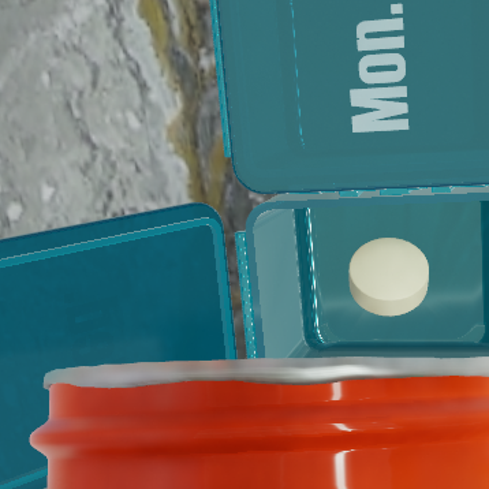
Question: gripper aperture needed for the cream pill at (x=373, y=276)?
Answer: 0.4 inches.

